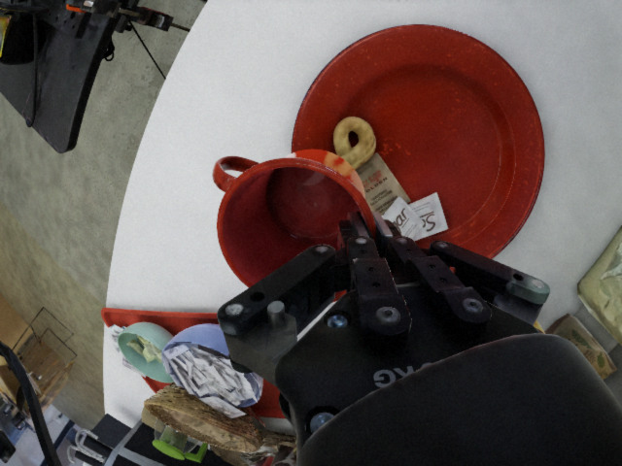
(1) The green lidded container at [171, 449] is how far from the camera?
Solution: 451 mm
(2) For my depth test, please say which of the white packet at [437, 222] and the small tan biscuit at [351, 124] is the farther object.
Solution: the white packet
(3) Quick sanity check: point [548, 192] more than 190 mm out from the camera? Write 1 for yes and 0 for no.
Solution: 1
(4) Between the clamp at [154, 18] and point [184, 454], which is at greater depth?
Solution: point [184, 454]
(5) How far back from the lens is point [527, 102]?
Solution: 199 mm
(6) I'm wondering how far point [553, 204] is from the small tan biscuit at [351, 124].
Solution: 259 mm
